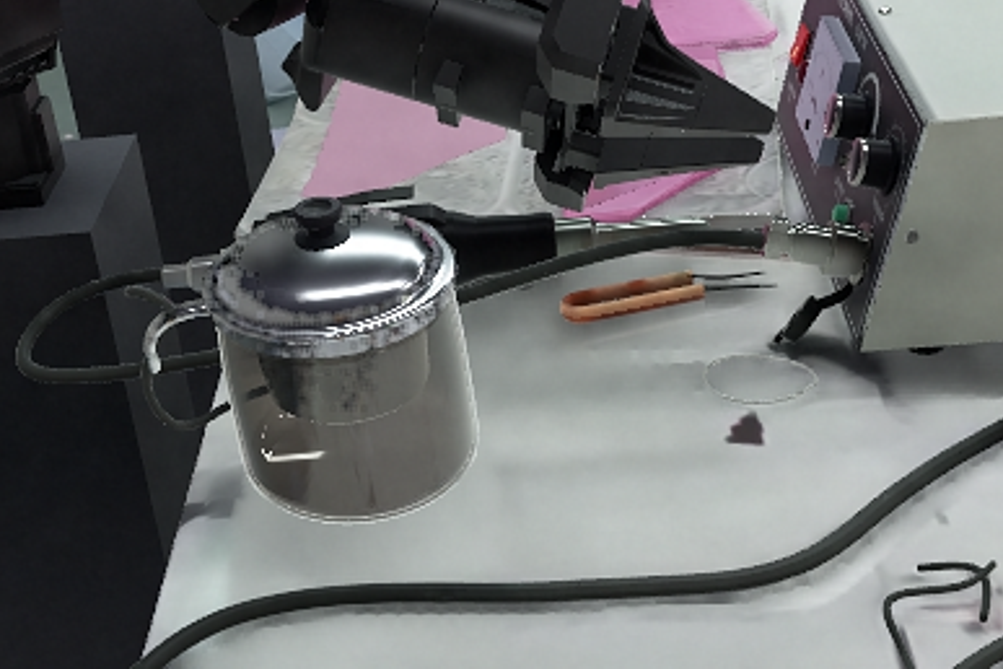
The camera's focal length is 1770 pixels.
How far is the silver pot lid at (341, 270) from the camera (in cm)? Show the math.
Real size ≈ 10.8 cm
Opposite edges: (207, 270), (456, 270)
Size in the image = 456 − 207 = 249 px
Depth = focal length × real size ÷ size in the image = 1770 × 10.8 ÷ 249 = 76.8 cm
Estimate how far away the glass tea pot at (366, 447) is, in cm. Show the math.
Real size ≈ 10.2 cm
Opposite edges: (236, 428), (473, 392)
Size in the image = √((473 − 236)² + (428 − 392)²) = 240 px
Depth = focal length × real size ÷ size in the image = 1770 × 10.2 ÷ 240 = 75.2 cm
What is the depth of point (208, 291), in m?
0.737
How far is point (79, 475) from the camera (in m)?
1.120
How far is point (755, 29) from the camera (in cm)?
112.9
